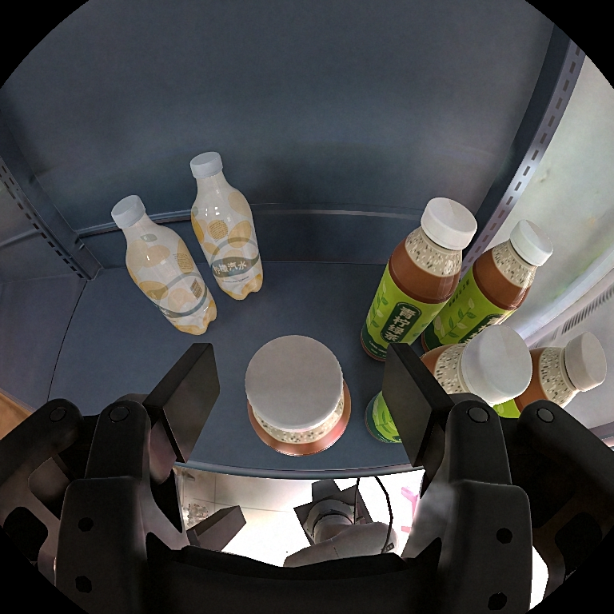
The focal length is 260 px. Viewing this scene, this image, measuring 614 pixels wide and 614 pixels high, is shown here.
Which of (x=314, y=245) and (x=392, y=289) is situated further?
(x=314, y=245)

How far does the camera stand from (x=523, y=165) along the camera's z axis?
19.1 cm

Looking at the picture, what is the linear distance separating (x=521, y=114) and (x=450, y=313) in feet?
0.831

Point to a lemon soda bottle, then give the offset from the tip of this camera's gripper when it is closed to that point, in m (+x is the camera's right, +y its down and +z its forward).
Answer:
[189, 312], offset (-0.133, -0.014, 0.184)

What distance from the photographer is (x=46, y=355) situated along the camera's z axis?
310 millimetres

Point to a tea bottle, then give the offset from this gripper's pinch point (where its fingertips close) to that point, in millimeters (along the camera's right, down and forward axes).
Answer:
(406,292), offset (80, -32, 97)

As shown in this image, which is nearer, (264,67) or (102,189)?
(264,67)

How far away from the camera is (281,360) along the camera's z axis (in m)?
0.100

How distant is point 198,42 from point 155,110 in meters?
0.089

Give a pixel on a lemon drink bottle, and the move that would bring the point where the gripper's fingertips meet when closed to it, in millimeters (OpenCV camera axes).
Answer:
(229, 212), offset (-74, -114, 142)

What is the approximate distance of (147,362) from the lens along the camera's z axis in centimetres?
31.5

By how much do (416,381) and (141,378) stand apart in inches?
14.28

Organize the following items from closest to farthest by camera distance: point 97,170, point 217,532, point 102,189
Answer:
point 97,170 → point 102,189 → point 217,532

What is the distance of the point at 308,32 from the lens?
132mm

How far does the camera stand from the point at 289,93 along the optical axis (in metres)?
0.189

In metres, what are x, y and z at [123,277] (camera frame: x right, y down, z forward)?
(-0.339, -0.055, 0.394)

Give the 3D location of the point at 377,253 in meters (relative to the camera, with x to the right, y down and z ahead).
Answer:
(0.111, -0.085, 0.393)

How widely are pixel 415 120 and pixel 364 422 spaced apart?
34.0 centimetres

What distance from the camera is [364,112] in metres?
0.203

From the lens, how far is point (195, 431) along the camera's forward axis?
0.067m
